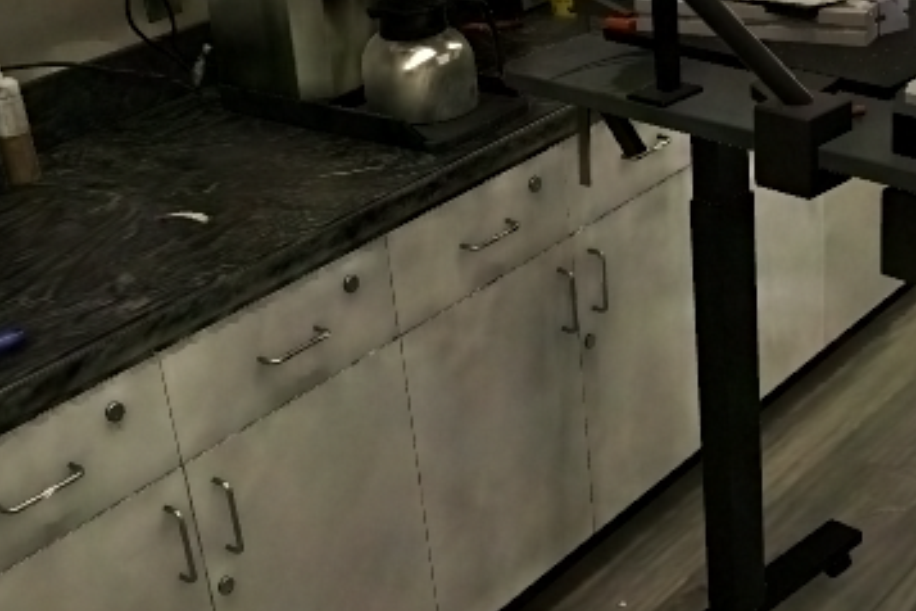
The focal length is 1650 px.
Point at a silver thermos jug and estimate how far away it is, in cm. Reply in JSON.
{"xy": [419, 88], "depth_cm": 236.7}
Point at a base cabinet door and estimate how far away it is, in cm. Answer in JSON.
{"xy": [519, 512], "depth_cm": 265.4}
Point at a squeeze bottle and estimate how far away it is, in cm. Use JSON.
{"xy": [8, 109], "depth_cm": 228.6}
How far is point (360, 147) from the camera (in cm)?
238.4
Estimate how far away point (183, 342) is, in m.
2.00
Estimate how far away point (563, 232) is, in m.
2.57
